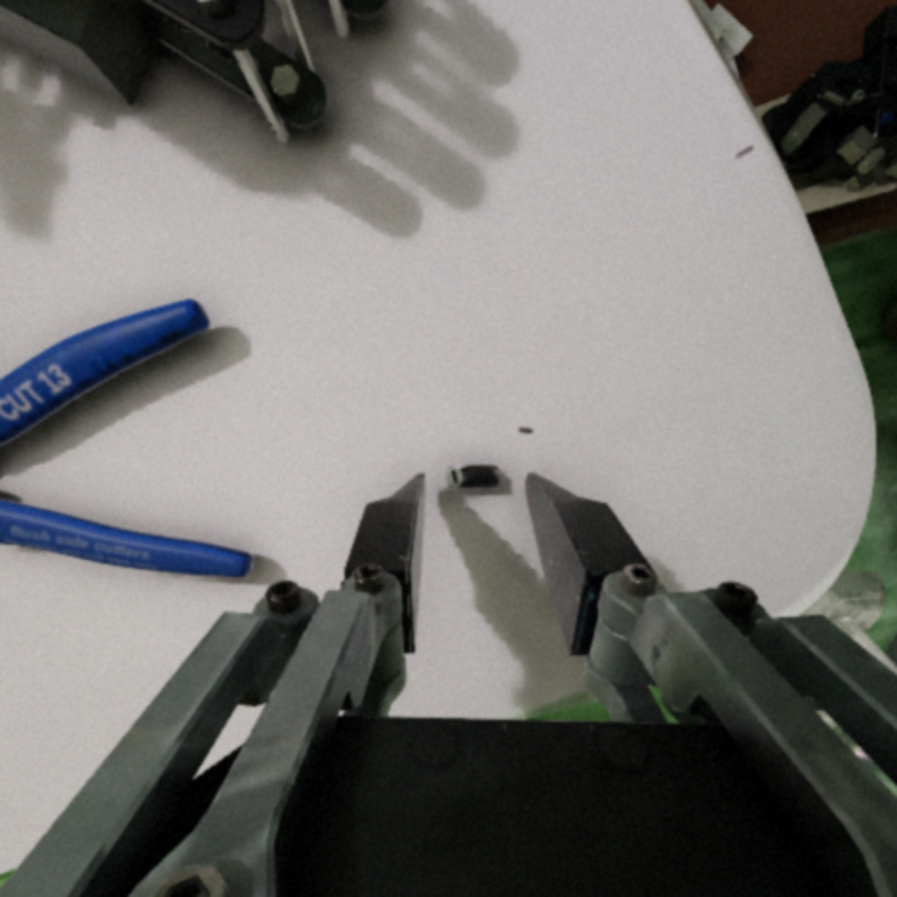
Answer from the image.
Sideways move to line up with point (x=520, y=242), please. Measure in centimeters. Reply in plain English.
The arm's lateral step to align the jaws with point (x=520, y=242) is 1.3 cm right.
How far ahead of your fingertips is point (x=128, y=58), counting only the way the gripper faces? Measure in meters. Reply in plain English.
Along the tool axis, point (x=128, y=58) sits beyond the tool tip by 0.042 m.
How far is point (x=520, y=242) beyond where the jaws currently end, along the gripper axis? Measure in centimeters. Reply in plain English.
The gripper's remaining advance to be level with point (x=520, y=242) is 3.3 cm.
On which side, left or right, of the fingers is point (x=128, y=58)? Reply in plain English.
Compared with the jaws, point (x=128, y=58) is off to the left.
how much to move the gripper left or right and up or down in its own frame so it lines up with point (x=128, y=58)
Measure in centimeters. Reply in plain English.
The sideways and vertical offset from the gripper's axis to point (x=128, y=58) is 9.8 cm left and 10.8 cm up.
